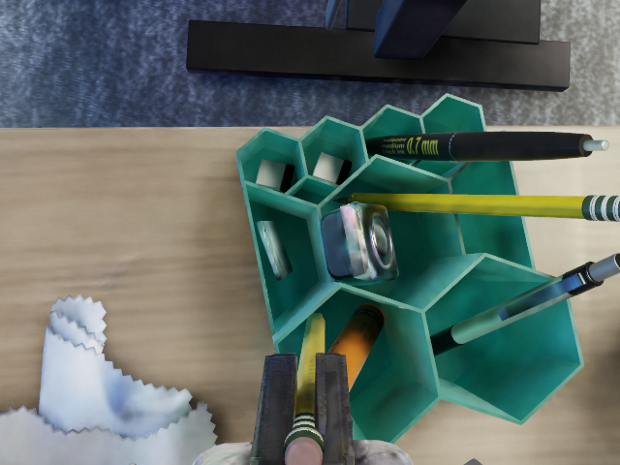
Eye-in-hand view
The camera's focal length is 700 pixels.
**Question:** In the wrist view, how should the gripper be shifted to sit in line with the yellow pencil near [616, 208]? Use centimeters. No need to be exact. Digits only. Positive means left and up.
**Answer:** -9, 2

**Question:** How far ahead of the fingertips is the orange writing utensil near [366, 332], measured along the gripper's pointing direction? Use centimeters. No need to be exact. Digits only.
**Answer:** 11

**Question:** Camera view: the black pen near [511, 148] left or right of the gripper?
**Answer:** right

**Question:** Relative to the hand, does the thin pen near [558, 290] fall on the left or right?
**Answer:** right

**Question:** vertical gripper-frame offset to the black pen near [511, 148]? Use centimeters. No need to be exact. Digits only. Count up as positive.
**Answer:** 3

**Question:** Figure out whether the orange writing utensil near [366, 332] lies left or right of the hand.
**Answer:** right

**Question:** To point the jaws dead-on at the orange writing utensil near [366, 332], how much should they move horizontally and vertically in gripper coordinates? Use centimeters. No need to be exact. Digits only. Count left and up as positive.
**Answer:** -2, -6

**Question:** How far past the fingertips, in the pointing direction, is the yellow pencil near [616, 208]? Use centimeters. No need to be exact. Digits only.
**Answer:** 6

